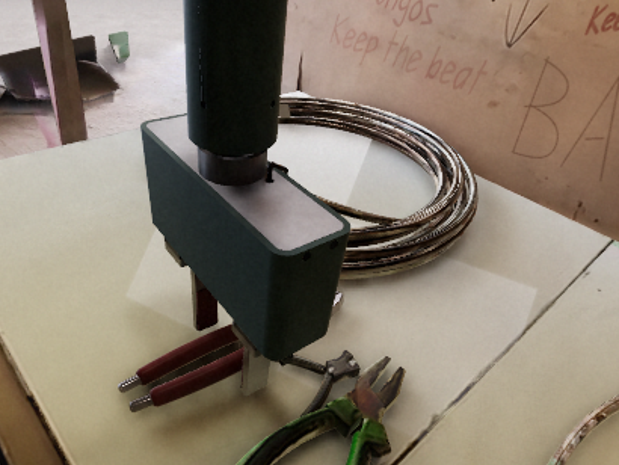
Tell me how far into the scene point 151,444 sits, measured from the camera. Around 31 centimetres
Range to the green handled pliers at 378,443? Around 31 centimetres
Which one is farther, camera-wise: the red handled pliers at 189,382 or point 203,3? The red handled pliers at 189,382
Q: distance between the red handled pliers at 189,382 and the green handled pliers at 378,443? Around 13 centimetres
Distance from camera: which is greater, point 406,435 or point 62,86? Point 62,86
What depth would a depth sensor at the camera report for point 403,314? Around 42 centimetres
